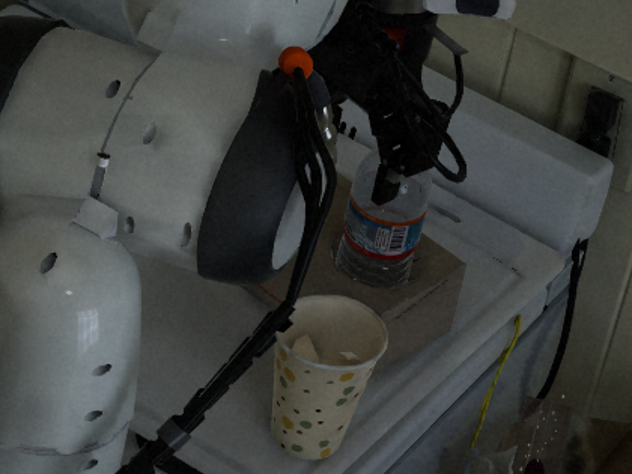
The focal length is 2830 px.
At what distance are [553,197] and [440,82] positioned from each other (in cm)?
15.3

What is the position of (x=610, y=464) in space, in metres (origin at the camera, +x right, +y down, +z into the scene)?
(0.272, 0.210, 2.615)

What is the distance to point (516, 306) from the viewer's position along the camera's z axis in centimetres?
243.2

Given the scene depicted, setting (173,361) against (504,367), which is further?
(504,367)

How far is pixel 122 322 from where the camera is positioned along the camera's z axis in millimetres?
1506

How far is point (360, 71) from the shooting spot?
193.8 centimetres

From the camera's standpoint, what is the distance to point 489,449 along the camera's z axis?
2.58 m

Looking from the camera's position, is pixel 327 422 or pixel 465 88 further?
pixel 465 88

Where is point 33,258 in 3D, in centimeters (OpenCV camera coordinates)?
(-14.9, 1.1, 148.9)

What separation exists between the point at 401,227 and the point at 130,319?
0.78m

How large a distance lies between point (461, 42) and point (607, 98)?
0.512 ft

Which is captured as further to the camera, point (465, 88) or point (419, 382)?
point (465, 88)

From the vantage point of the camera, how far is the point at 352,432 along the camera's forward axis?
7.448 feet

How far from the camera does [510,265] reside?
2474 mm

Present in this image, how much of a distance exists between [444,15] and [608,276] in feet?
0.94

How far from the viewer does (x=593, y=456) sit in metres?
2.61

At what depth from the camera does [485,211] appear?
2.54 meters
